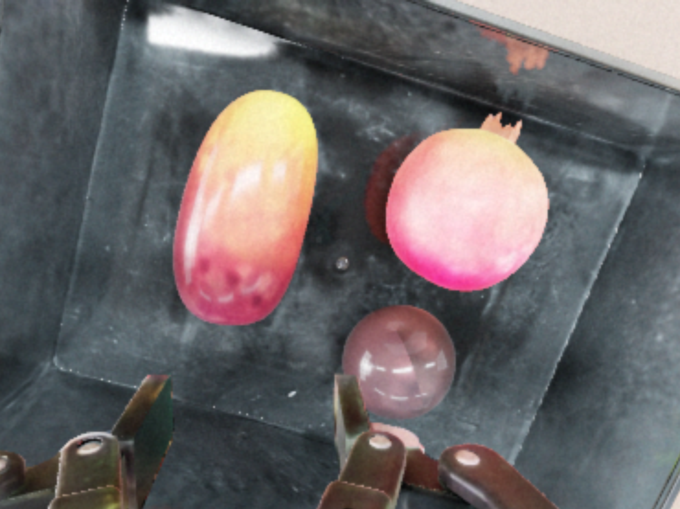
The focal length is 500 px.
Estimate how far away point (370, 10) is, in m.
0.194
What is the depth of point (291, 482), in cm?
27.3
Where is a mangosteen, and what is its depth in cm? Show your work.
Position in the image: (407, 362)
Edge pixels: (370, 312), (431, 409)
Size in the image = sqrt((431 - 370)**2 + (409 - 312)**2) = 115 px
Physical size ~ 6.0 cm
Depth = focal length * physical size / size in the image = 500 * 6.0 / 115 = 26.1 cm
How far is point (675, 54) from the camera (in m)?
0.279
